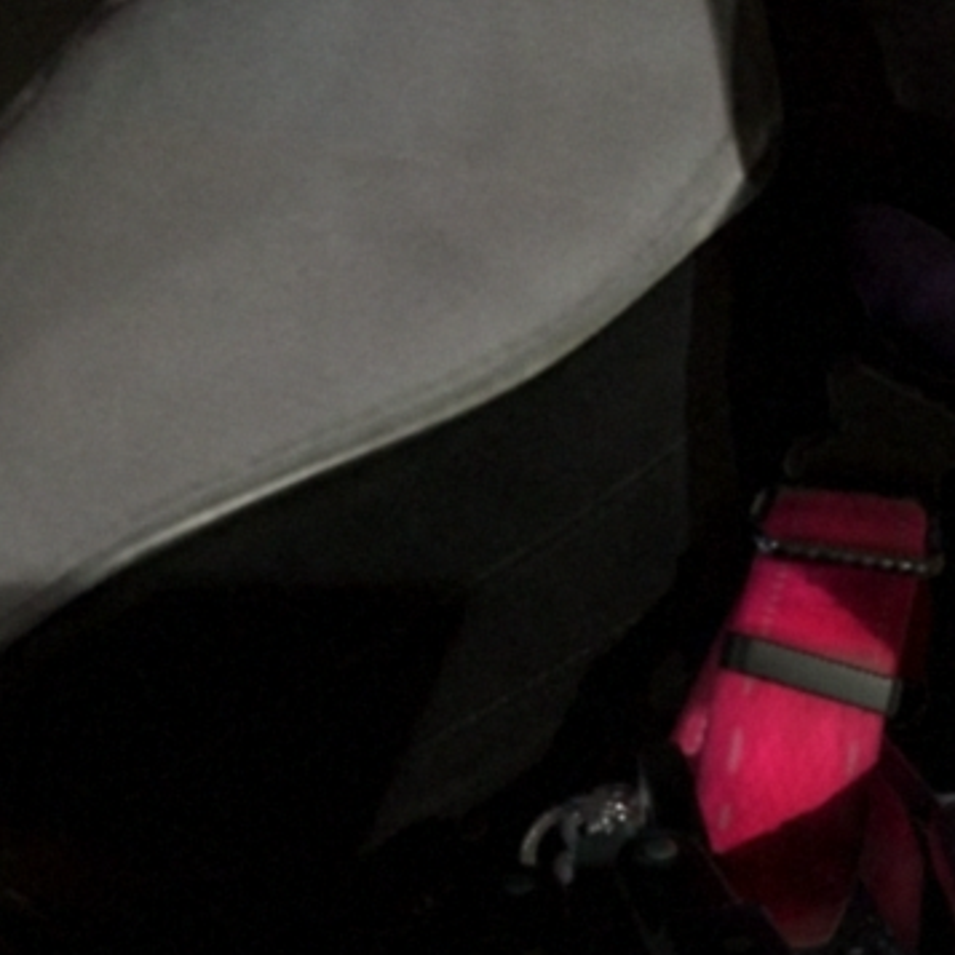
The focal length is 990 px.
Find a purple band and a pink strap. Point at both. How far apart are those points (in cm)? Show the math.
Purple band: at (916, 282), depth: about 15.9 cm
Pink strap: at (771, 694), depth: about 14.6 cm
Difference in the image plane: about 7.6 cm
Depth difference = 15.9 - 14.6 = 1.3 cm
Distance = sqrt(difference in the image plane^2 + depth difference^2) = sqrt(7.6^2 + 1.3^2) = 7.7 cm
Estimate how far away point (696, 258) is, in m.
0.128
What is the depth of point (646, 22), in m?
0.096
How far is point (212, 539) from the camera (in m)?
0.119
